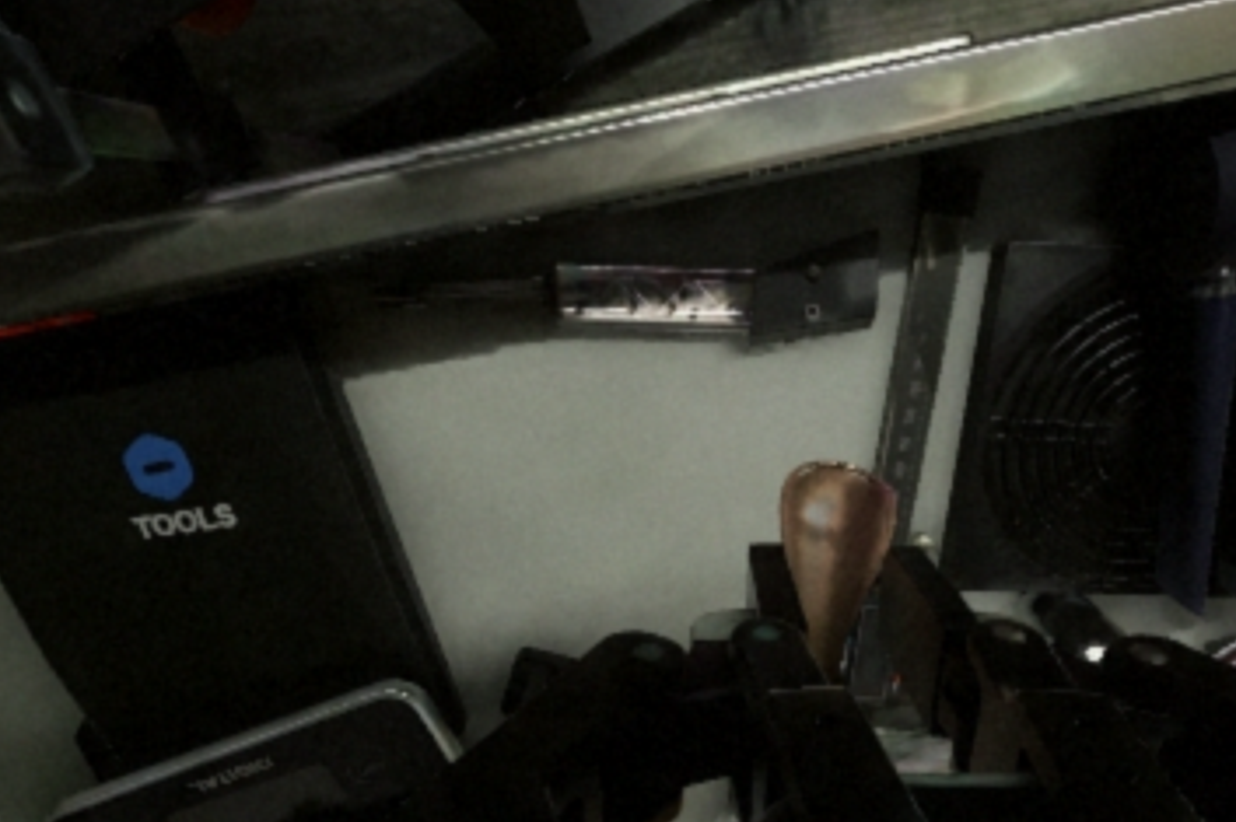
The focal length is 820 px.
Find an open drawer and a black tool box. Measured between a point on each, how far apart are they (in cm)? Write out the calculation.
Open drawer: at (688, 459), depth ≈ 29.9 cm
Black tool box: at (145, 487), depth ≈ 26.8 cm
Gap in the image plane ≈ 17.9 cm
Depth gap = 29.9 - 26.8 = 3.1 cm
Straight-line distance = √(gap in the image plane² + depth gap²) = √(17.9² + 3.1²) = 18.2 cm
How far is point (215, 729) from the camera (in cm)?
31.1
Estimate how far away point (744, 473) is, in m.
0.30
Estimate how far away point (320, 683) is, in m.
0.30
